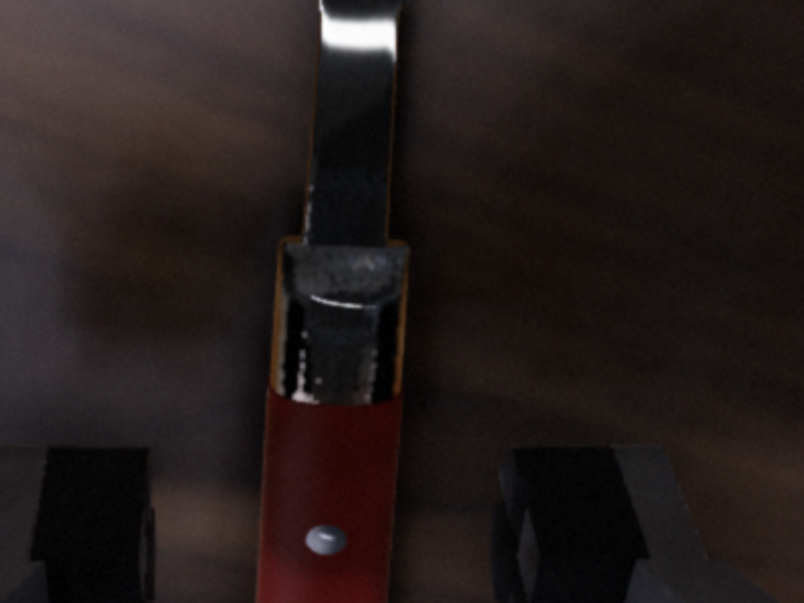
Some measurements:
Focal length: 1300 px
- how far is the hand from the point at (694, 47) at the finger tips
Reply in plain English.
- The gap is 5.4 cm.
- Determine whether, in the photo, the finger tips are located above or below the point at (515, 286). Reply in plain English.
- The finger tips appear below the point at (515, 286) in the photo.
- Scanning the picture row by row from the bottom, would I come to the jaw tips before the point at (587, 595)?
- No.
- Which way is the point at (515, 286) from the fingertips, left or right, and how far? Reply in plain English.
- 1.9 cm to the right.
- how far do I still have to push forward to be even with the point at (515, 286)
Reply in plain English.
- 1.3 cm forward.
